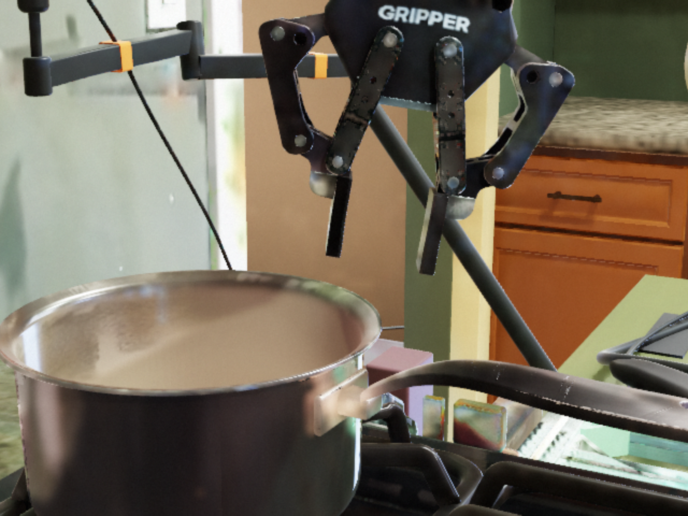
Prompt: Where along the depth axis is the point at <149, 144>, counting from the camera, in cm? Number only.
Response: 129.5

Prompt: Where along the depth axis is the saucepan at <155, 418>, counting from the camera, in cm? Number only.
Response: 44.1

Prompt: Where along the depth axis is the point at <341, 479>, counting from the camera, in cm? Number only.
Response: 49.5

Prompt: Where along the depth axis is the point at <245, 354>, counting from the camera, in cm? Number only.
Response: 60.6

